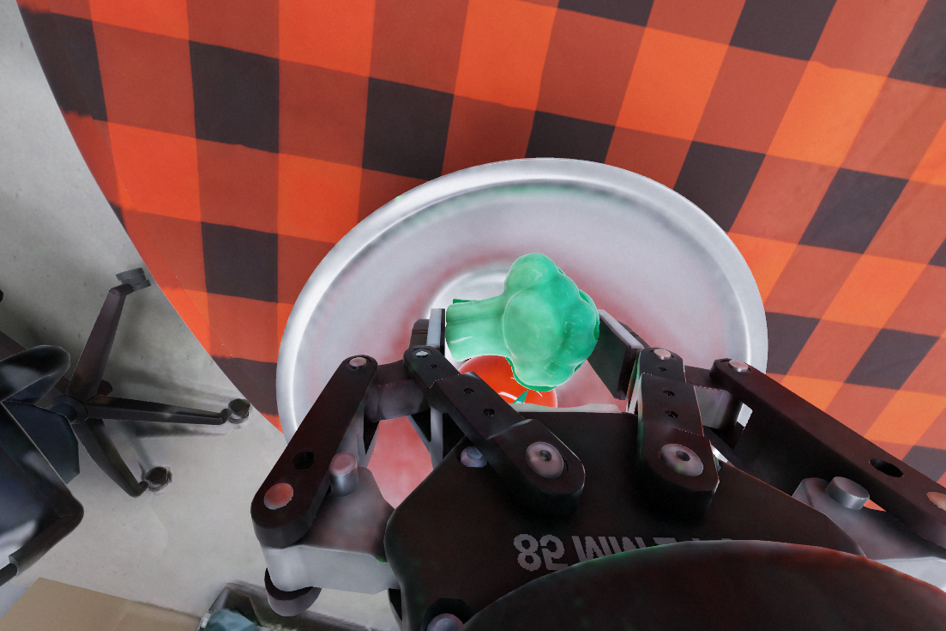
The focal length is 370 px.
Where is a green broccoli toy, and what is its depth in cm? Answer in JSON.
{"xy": [540, 349], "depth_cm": 12.9}
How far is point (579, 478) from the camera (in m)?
0.066
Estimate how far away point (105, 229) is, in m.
0.923
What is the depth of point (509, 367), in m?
0.192
